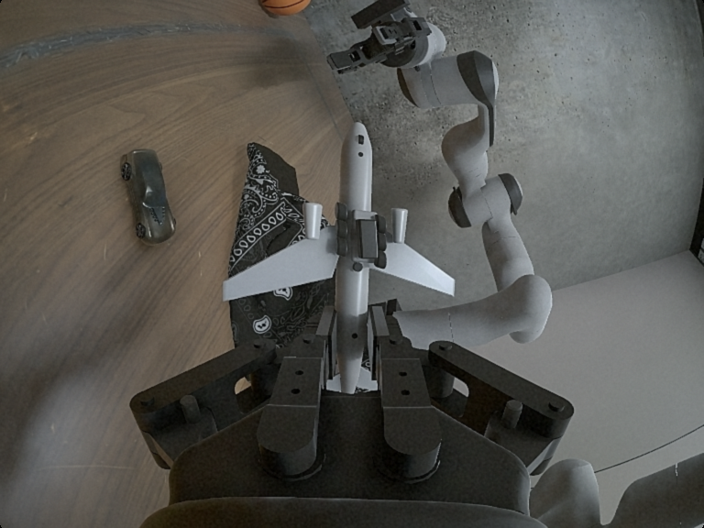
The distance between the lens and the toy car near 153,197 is 196mm.
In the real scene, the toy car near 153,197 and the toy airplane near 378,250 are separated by 182mm, point to point.
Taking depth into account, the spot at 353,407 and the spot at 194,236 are 241mm apart.
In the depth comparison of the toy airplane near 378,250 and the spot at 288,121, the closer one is the toy airplane near 378,250.
